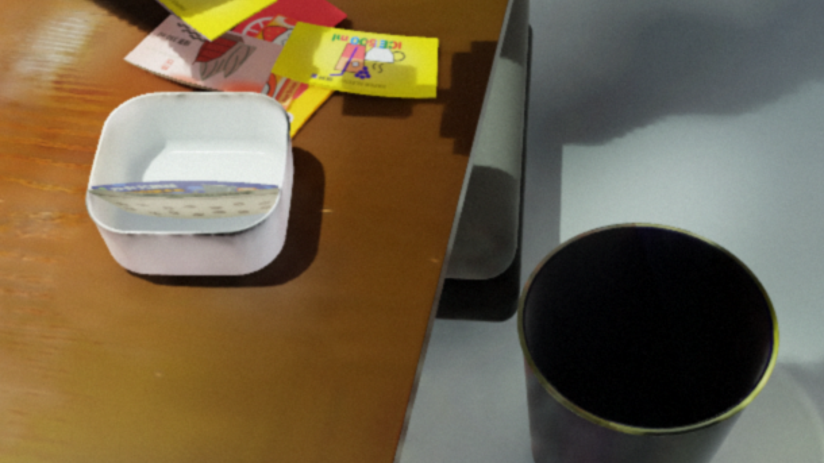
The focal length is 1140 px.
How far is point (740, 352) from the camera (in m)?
1.186
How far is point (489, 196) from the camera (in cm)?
128.5
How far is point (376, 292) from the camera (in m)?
0.732
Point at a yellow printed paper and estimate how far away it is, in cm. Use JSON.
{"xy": [220, 2], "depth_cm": 77.3}
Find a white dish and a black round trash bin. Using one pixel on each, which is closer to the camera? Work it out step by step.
White dish: at (161, 138), depth ≈ 80.0 cm
Black round trash bin: at (613, 373), depth ≈ 137.2 cm
Compare the depths: 80.0 < 137.2
Closer: white dish
